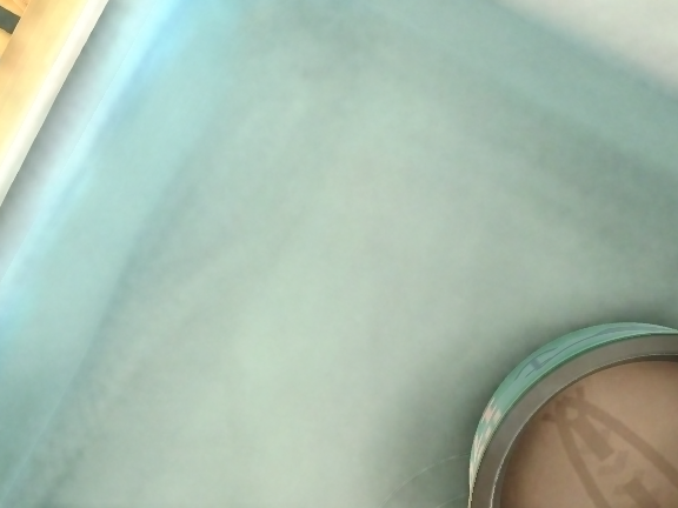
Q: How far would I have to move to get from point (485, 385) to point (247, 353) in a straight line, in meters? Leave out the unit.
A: 0.048
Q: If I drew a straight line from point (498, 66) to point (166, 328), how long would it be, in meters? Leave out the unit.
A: 0.085
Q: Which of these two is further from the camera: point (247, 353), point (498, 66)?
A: point (247, 353)
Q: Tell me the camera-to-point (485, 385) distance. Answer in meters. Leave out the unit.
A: 0.211
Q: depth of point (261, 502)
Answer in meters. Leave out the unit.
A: 0.215
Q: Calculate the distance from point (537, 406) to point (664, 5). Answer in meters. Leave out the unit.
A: 0.067
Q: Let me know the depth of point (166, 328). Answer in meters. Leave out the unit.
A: 0.214
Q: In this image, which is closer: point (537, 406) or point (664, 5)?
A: point (664, 5)
